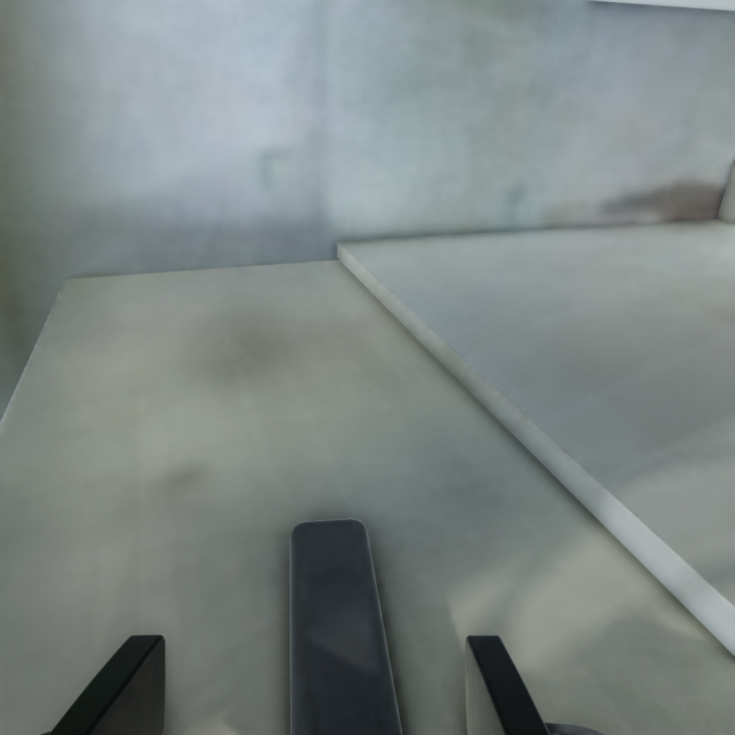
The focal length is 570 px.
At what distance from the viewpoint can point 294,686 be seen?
13.0cm

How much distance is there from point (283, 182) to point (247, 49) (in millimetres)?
89

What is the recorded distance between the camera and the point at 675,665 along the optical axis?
151 mm

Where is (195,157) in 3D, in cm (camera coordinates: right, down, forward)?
(-12.2, -14.8, 40.5)

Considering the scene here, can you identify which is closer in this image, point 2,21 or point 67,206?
point 2,21

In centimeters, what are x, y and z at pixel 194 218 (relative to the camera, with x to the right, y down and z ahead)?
(-12.7, -11.0, 42.4)

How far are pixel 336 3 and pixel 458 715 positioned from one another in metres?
0.42

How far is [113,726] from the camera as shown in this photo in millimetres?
98

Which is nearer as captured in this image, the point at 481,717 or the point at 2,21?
the point at 481,717

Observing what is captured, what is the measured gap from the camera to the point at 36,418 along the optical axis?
24.9 cm

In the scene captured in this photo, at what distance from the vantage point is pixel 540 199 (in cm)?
50.4

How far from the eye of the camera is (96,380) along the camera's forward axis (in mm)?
280

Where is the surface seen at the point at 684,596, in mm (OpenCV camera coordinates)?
(92, 66, 167)

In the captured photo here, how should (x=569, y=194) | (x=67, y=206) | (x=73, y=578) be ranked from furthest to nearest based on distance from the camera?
(x=569, y=194) → (x=67, y=206) → (x=73, y=578)

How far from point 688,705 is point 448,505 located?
0.09 meters

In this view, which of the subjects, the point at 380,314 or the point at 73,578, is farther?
the point at 380,314

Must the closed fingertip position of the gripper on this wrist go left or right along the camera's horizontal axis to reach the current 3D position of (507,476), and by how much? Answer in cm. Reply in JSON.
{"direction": "right", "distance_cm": 6.4}

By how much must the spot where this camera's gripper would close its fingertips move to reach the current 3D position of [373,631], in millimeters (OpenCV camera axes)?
(12, -3, 12)

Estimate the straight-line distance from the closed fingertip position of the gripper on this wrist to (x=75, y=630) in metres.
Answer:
0.07

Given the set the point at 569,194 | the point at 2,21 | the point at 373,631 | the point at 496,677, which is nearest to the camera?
the point at 496,677

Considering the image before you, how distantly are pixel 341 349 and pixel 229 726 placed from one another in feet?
0.68

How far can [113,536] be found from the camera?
187mm

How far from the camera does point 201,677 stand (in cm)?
14.5

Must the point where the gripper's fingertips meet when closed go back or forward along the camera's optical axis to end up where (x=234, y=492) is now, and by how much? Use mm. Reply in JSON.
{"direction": "forward", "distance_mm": 79}

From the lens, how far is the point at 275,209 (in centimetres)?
43.9

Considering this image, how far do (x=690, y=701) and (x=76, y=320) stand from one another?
34.4 centimetres

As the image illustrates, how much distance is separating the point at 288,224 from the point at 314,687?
1.217ft
